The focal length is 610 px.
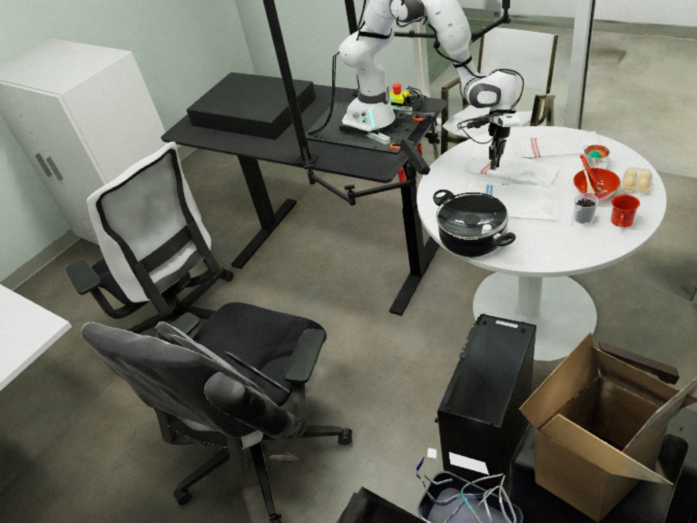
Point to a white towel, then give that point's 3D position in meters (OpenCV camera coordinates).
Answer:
[539,170], at (0.755, -0.361, 2.397)

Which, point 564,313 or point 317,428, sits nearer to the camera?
point 317,428

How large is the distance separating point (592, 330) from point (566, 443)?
4.671 feet

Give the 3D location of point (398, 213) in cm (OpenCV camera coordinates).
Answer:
(28.8, -27.2, 346.2)

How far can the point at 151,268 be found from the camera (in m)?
2.538

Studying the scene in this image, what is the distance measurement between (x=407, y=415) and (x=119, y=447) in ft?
4.062

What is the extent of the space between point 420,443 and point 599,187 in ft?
3.916

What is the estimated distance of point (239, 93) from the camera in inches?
111.04

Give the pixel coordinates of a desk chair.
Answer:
(237, 408)

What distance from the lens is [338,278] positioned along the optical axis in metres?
3.151

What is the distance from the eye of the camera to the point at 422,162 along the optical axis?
1.960 meters

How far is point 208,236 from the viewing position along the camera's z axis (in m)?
2.762

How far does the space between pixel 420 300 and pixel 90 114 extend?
1.800m

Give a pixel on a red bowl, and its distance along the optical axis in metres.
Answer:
(612, 183), 2.239 metres

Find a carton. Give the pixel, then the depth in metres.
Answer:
(596, 427), 1.631 metres

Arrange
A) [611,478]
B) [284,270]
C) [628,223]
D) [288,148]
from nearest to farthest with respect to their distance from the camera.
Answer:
[611,478] → [628,223] → [288,148] → [284,270]

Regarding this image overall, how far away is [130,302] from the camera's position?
2.575m

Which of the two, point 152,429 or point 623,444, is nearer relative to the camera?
point 623,444

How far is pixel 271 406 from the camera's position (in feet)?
5.912

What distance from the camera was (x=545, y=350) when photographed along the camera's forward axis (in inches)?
103.29

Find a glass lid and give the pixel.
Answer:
(487,220)

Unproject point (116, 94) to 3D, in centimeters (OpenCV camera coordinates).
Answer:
(-112.5, -80.8, 294.0)
